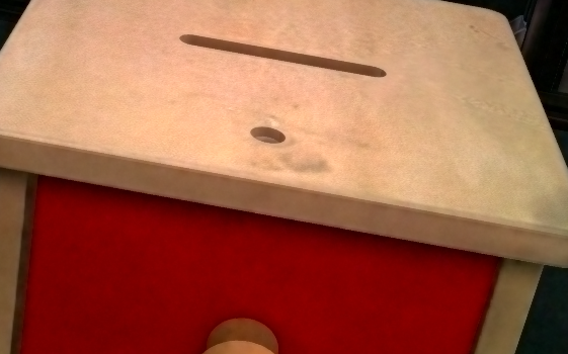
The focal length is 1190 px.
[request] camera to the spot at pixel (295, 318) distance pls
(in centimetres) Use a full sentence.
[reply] The spot at pixel (295, 318) appears at a camera distance of 30.0 cm.
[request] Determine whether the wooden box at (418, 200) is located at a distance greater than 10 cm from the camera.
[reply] Yes
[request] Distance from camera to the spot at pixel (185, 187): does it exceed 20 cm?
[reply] Yes
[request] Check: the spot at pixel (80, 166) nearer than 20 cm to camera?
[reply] No
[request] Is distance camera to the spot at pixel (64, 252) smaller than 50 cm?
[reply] Yes
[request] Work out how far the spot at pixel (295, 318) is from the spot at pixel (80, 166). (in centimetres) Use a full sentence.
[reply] The spot at pixel (295, 318) and the spot at pixel (80, 166) sit about 6.8 cm from each other.
